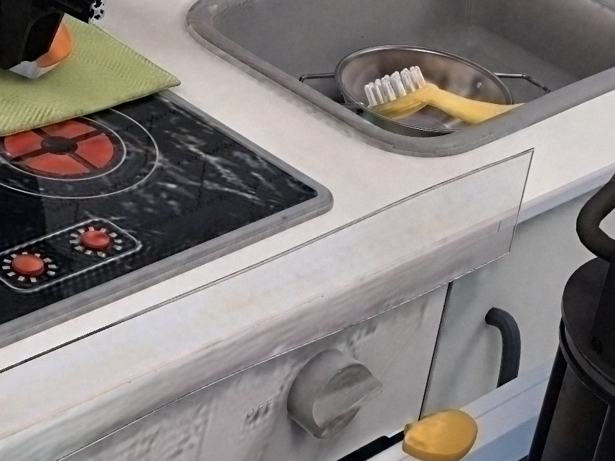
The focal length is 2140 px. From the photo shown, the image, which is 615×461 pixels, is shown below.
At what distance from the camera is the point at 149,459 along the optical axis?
0.882 meters

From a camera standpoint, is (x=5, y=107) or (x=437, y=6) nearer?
(x=5, y=107)

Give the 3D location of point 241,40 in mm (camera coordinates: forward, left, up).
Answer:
(1138, 35, 101)

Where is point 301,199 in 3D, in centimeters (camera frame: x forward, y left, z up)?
(95.8, 0.3, 1.4)

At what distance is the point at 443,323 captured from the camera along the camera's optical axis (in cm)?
100.9

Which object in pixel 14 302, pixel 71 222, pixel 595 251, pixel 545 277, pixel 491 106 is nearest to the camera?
pixel 595 251

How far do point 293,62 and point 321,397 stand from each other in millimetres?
299

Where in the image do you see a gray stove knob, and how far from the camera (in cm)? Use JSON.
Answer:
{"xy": [337, 373], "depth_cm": 92.8}

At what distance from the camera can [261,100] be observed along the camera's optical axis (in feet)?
3.415

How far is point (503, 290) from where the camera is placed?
1036mm

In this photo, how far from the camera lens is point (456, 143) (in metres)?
1.025

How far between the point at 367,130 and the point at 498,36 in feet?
0.843

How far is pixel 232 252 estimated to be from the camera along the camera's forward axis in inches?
36.21

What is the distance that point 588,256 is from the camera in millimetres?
1085

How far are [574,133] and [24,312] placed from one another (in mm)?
332

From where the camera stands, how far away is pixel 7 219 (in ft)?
2.975

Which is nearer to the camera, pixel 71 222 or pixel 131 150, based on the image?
pixel 71 222
